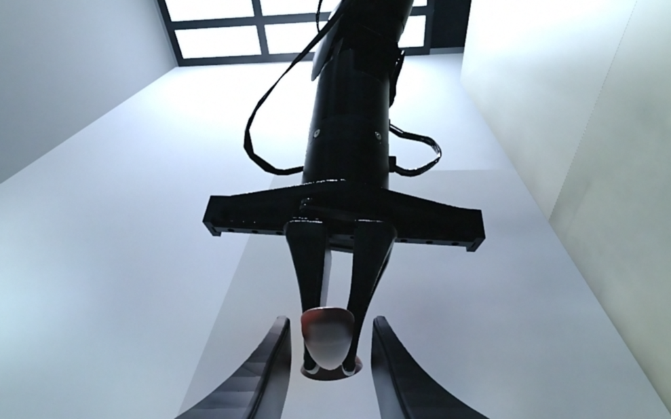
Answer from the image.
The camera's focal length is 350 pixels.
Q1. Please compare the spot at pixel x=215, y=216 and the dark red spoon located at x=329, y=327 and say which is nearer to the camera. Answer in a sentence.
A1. For the spot at pixel x=215, y=216 versus the dark red spoon located at x=329, y=327, closer to the camera is the dark red spoon located at x=329, y=327.

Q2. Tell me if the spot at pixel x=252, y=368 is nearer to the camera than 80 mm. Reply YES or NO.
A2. NO.

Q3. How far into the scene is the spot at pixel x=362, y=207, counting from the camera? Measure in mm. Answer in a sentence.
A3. The range from the camera to the spot at pixel x=362, y=207 is 198 mm.

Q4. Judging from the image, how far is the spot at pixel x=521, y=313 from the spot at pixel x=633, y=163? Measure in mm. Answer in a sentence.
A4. In the real scene, the spot at pixel x=521, y=313 and the spot at pixel x=633, y=163 are separated by 384 mm, point to point.

